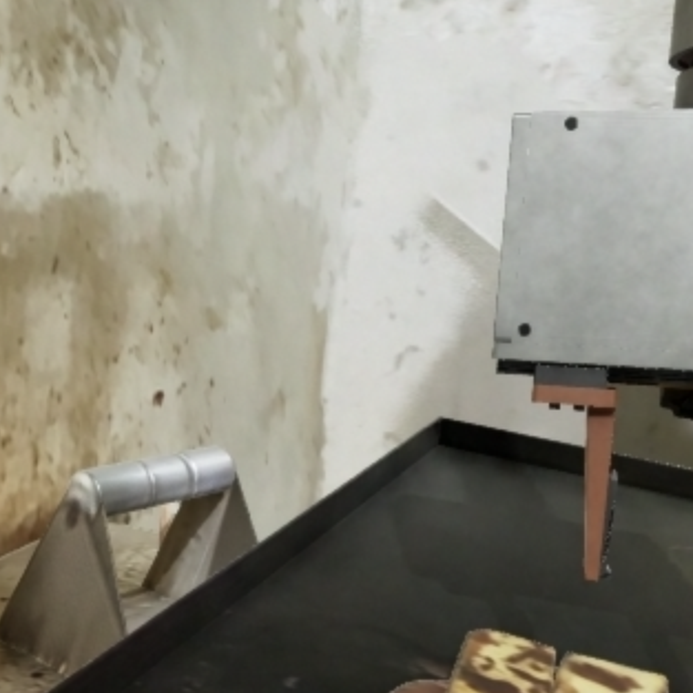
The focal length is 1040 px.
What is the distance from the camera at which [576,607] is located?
1.739 ft

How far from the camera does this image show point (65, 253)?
735 millimetres

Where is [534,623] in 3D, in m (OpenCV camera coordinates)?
(0.089, 0.133, 0.500)

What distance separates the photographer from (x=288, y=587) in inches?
19.38

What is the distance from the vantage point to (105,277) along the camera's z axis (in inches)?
31.18

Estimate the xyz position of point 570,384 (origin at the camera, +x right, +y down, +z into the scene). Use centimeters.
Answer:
(7.4, 1.4, 36.7)

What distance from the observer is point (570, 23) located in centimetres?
119.4

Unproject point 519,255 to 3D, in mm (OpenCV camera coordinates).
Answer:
(57, -29, 368)

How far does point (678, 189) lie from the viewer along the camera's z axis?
359mm

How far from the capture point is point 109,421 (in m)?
0.826

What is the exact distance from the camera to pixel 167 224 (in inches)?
34.50

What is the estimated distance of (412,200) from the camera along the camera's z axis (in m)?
1.267
